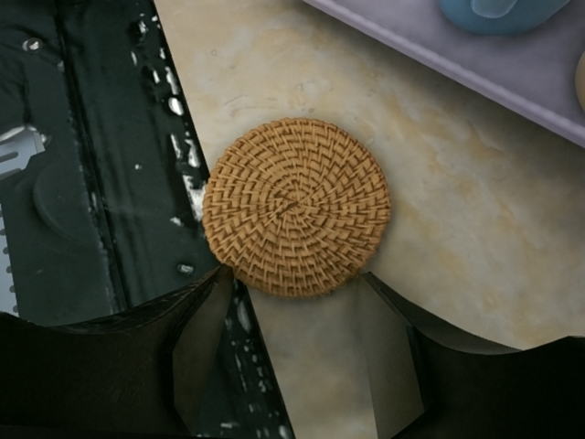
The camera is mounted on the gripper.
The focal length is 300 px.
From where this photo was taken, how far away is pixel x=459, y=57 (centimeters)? I'd estimate 15.1 cm.
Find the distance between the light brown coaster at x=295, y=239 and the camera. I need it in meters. Estimated at 0.156 m.
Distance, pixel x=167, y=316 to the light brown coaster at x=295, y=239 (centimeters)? Somewhere around 8.0 cm.
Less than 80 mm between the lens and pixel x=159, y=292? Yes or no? No
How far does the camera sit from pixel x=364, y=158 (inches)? It's 6.4 in away.
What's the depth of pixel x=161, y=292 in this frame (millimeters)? It's 160 mm away.
